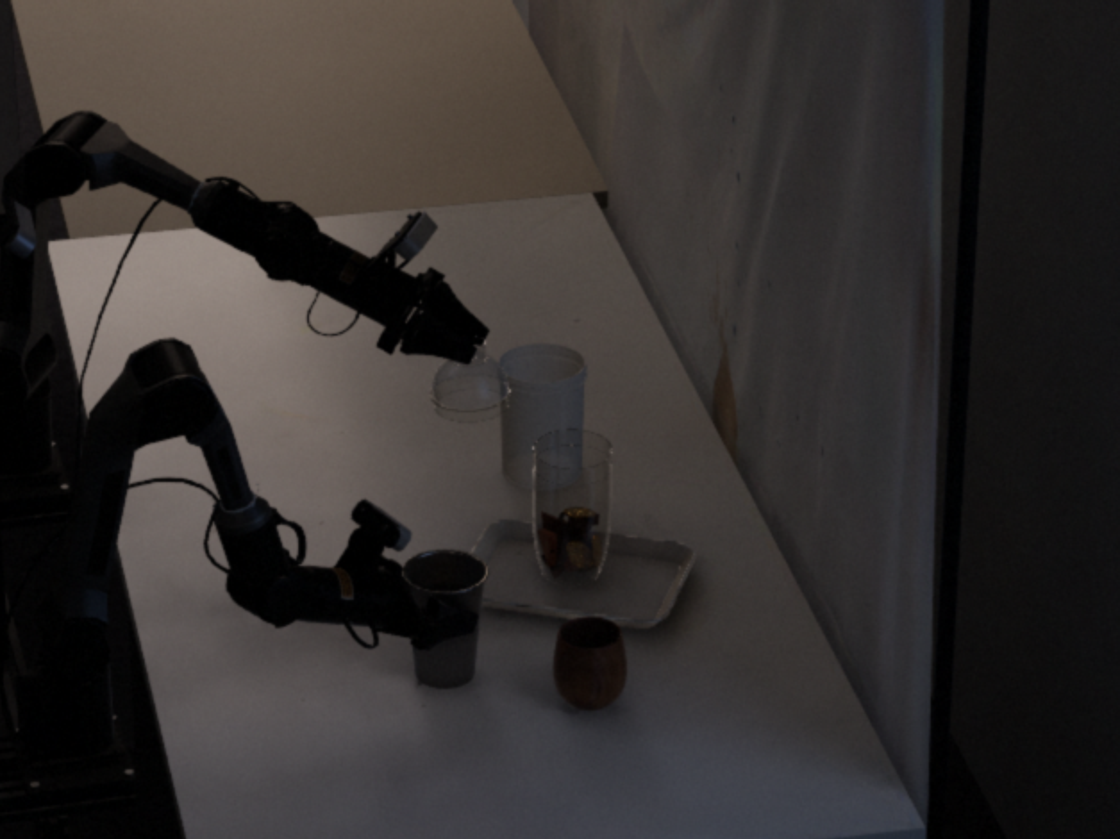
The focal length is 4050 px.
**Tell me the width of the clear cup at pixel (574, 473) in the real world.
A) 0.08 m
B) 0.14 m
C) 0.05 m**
A)

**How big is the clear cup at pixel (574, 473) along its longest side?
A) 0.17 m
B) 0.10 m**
A)

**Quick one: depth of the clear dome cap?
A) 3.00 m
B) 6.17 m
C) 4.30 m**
C)

